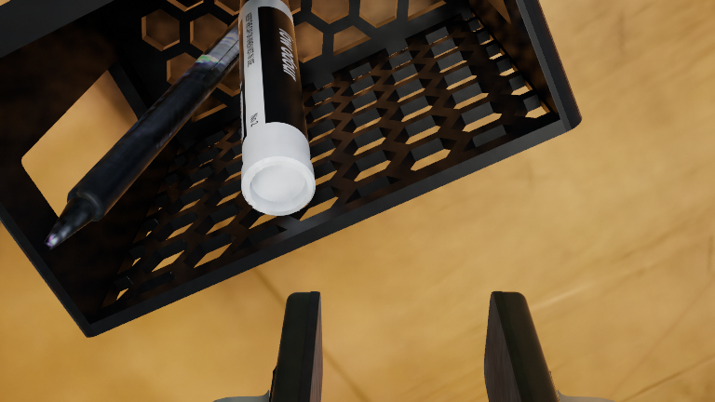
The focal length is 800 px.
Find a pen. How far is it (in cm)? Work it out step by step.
Location: (179, 107)
Opposite edges: (133, 125), (160, 151)
Apparent size = √((160 − 133)² + (151 − 125)²) = 37 px
Physical size ≈ 1.1 cm
Distance = focal length × physical size / apparent size = 800 × 1.1 / 37 = 23.8 cm
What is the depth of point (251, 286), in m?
0.351
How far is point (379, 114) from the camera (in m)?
0.246
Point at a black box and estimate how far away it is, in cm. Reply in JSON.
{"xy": [41, 43], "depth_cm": 23.7}
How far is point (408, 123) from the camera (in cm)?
22.0
